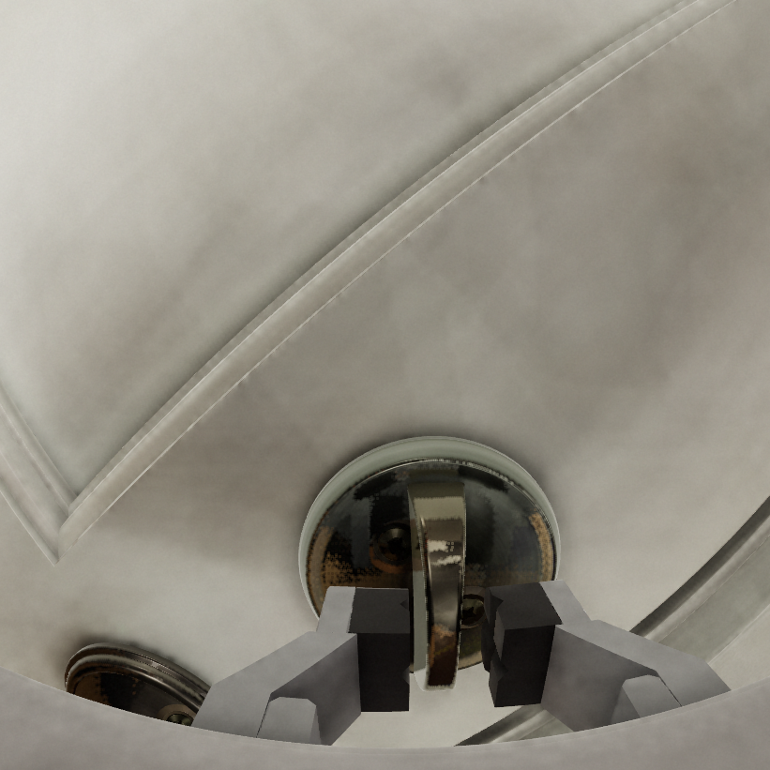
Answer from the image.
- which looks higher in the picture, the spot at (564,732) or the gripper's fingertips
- The gripper's fingertips
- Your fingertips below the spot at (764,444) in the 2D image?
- Yes
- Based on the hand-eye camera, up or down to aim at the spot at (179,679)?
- Down
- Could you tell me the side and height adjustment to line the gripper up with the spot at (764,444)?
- Right 96 mm and up 24 mm
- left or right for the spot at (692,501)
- Right
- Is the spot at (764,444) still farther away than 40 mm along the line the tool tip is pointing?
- No
